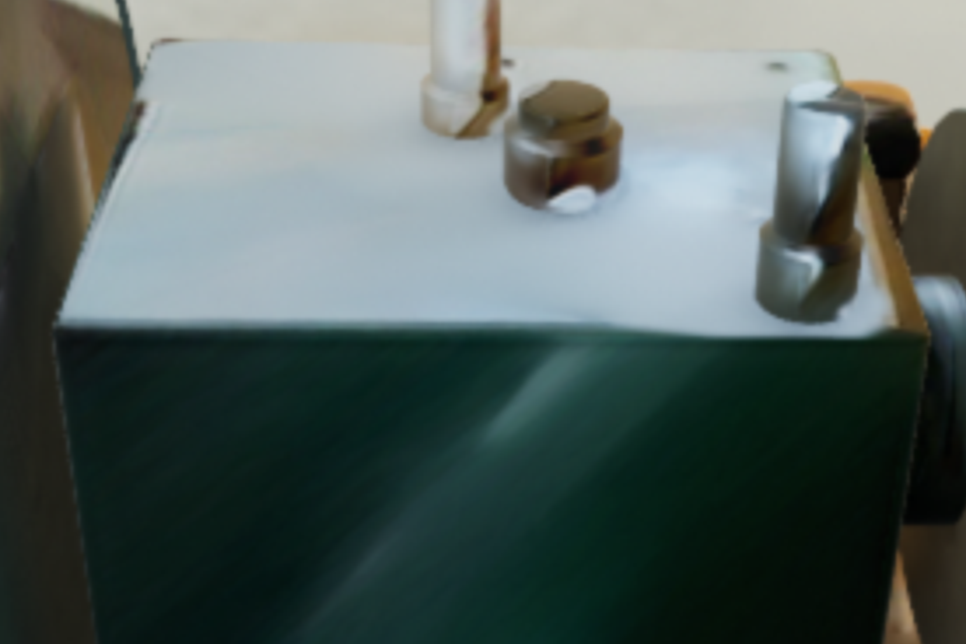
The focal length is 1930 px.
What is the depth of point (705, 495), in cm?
54.4
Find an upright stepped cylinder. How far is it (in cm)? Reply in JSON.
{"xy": [463, 75], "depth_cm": 59.2}
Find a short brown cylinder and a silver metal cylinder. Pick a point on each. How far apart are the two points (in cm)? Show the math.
Short brown cylinder: pixel (575, 155), depth ≈ 55.5 cm
Silver metal cylinder: pixel (806, 208), depth ≈ 50.7 cm
Gap across the image ≈ 6.6 cm
Depth gap = 55.5 - 50.7 = 4.8 cm
Straight-line distance = √(gap across the image² + depth gap²) = √(6.6² + 4.8²) = 8.2 cm
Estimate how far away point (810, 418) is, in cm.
53.2
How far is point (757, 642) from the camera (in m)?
0.576
